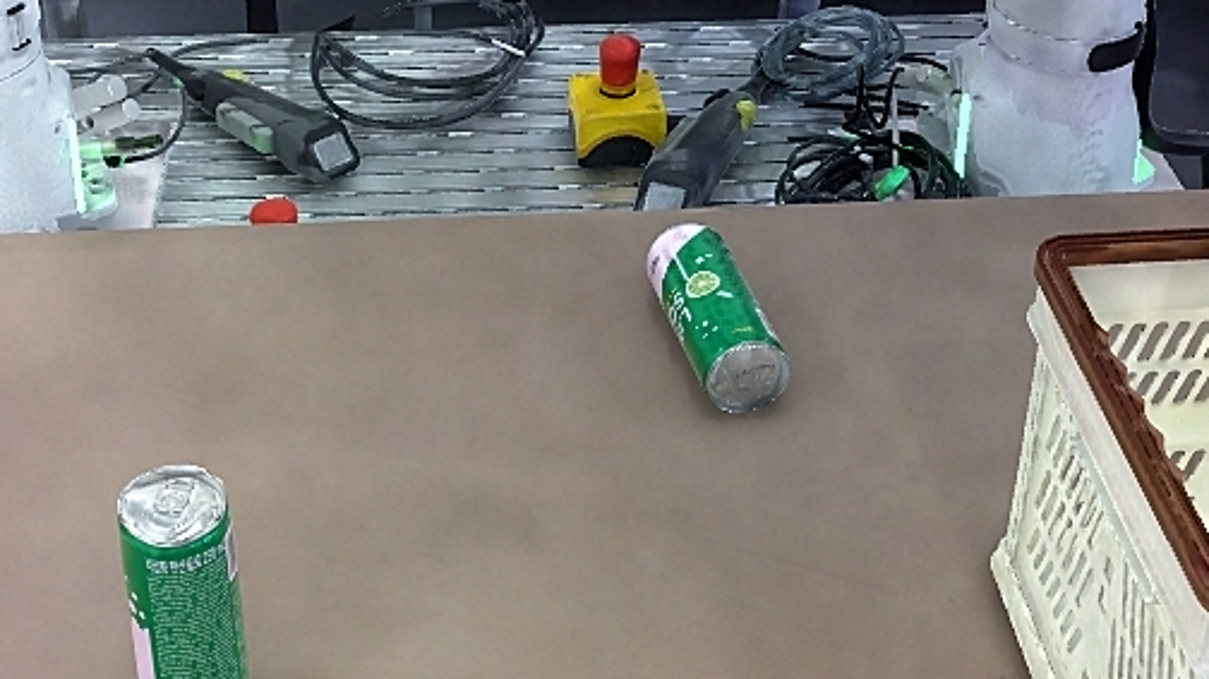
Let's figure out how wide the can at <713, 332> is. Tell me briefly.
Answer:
Somewhere near 0.05 m.
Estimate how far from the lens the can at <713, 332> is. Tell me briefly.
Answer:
Depth: 1.13 m.
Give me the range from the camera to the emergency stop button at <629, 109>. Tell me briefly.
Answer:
1.58 m, roughly.
